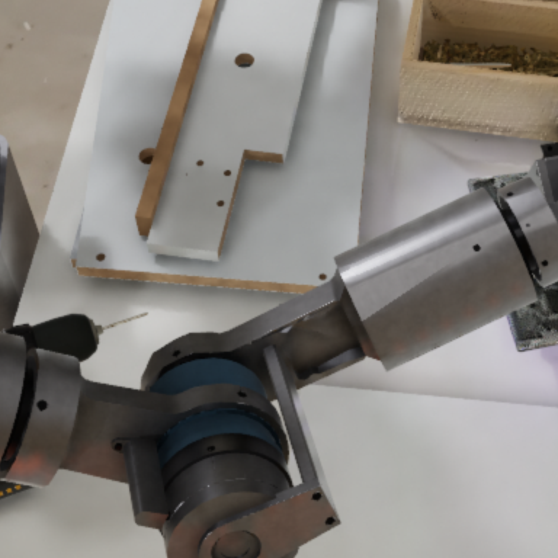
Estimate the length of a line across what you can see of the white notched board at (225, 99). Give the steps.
Real span ≈ 11.3 cm
Edge pixels: (175, 84), (293, 121)
Span in pixels = √((293 - 175)² + (121 - 84)²) = 124 px
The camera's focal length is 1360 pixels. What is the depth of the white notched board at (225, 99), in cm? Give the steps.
Depth = focal length × real span / span in pixels = 1360 × 11.3 / 124 = 123.9 cm
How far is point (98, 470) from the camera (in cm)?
69.1
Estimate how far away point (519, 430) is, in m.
1.082
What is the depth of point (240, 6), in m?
1.315
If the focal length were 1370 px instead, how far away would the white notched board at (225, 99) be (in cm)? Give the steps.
Depth = focal length × real span / span in pixels = 1370 × 11.3 / 124 = 124.8 cm
